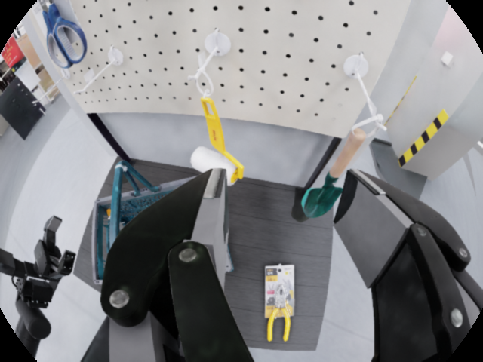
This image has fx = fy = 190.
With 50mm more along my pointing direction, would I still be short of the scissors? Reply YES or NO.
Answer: YES.
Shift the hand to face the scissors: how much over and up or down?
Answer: 214mm left, 118mm up.
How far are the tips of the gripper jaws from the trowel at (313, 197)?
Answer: 238mm.
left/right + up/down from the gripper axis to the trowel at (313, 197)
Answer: 99mm right, 113mm down.
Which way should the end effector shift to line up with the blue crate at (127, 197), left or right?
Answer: Left.
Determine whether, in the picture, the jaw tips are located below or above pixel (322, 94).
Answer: Below.
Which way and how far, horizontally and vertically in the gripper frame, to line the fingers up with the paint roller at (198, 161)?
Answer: 86mm left, 61mm down.
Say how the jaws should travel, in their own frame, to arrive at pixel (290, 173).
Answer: 111mm right, 153mm down, 378mm forward.
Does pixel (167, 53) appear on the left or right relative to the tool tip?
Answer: Left.
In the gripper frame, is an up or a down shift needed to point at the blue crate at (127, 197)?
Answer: Down.
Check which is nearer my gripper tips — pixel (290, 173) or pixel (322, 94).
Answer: Pixel (322, 94).
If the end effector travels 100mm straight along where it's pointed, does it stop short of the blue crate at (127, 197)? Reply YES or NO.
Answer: YES.
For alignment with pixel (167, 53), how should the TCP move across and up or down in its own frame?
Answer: 121mm left, 109mm up.
